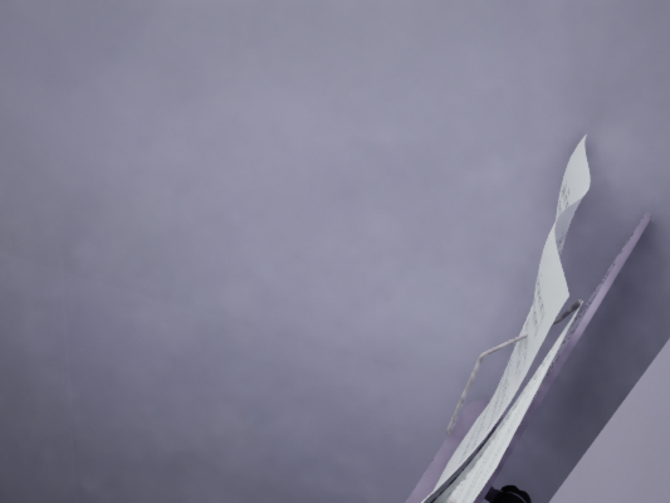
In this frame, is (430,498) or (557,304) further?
(430,498)

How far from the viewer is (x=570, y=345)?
5.759 feet

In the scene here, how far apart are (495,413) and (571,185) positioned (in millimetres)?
201

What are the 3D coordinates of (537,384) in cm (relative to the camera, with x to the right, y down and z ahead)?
(13.9, 9.1, 169.3)

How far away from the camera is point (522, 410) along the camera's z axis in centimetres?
168.3

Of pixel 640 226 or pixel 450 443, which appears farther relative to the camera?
pixel 450 443

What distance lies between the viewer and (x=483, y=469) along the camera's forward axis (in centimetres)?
171.3

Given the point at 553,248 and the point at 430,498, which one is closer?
the point at 553,248

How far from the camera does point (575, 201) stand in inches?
73.22

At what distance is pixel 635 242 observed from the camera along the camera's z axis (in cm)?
186.6

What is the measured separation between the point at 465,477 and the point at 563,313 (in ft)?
0.580

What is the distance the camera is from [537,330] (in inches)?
69.54

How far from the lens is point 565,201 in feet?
6.188

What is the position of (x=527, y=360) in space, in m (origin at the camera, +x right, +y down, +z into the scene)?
(0.139, 0.079, 1.777)

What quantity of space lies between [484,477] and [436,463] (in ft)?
1.187

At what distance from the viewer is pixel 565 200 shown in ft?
6.190

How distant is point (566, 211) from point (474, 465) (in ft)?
0.653
